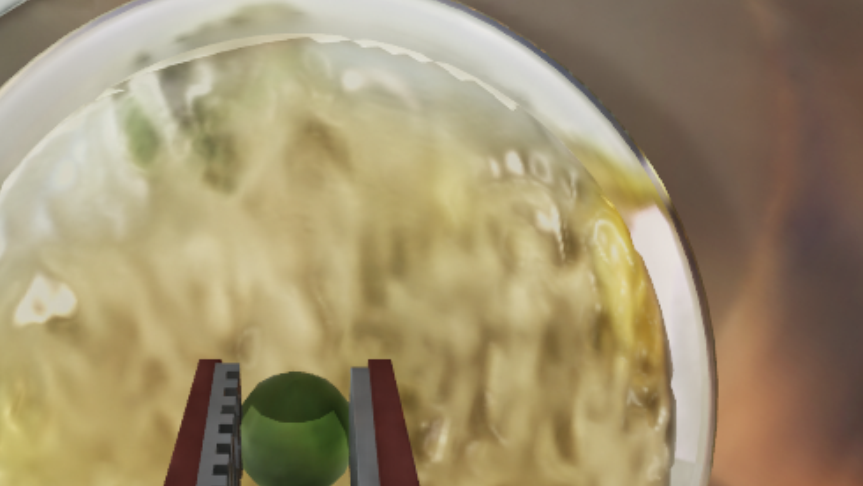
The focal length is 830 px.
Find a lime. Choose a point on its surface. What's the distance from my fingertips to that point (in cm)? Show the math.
Where the fingertips would meet: at (295, 406), depth ≈ 14.2 cm
Lime: at (291, 435), depth ≈ 13.5 cm
Ahead = object depth − fingertip depth = 13.5 − 14.2 = -0.7 cm
Right of the fingertips ≈ -0.1 cm
Down from the fingertips ≈ 0.3 cm
Distance = √(ahead² + right² + down²) = √((-0.7)² + (-0.1)² + 0.3²) = 0.8 cm
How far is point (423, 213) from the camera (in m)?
0.20
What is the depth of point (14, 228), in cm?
20.8
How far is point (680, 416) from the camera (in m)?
0.21
